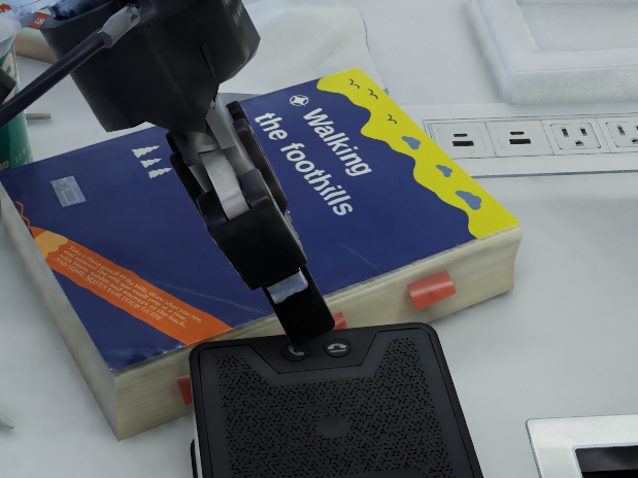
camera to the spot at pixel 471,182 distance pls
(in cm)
It's roughly 69 centimetres from the lens.
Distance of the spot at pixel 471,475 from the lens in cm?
The spot at pixel 471,475 sits about 51 centimetres away.
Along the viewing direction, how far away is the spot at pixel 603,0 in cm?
Close to 90 centimetres.
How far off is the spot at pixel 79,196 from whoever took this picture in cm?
The depth is 68 centimetres.
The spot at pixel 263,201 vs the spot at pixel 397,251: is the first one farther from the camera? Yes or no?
no
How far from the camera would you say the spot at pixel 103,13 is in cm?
Approximately 45 centimetres.
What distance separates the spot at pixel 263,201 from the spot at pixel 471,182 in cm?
26 centimetres or so.
